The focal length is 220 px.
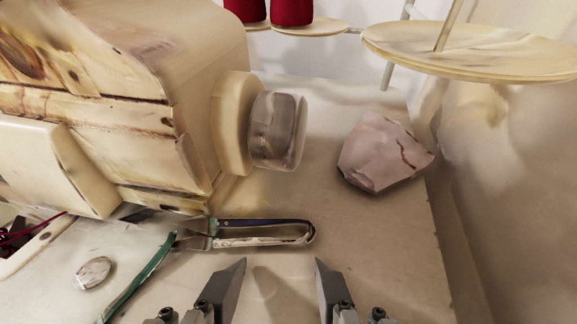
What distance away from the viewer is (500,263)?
6.73 inches

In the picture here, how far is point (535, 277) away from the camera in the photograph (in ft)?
0.468

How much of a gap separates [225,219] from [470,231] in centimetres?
22.6

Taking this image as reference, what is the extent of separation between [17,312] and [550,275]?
0.325 meters

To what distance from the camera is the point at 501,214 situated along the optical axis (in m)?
0.180

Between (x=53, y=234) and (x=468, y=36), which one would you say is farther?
(x=53, y=234)

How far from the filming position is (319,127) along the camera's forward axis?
29.1cm

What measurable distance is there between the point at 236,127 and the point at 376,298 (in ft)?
0.489

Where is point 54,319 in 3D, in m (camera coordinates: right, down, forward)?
(-0.142, 0.096, 0.137)

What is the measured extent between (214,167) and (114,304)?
0.349 ft

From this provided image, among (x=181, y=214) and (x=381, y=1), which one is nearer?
(x=181, y=214)

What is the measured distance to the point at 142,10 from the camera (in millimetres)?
135

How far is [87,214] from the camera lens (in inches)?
7.10

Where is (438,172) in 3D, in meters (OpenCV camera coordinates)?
(0.200, 0.014, 0.301)

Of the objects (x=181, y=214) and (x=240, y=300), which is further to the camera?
(x=181, y=214)

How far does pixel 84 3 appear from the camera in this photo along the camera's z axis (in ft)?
0.361

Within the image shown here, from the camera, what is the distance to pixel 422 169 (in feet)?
0.725
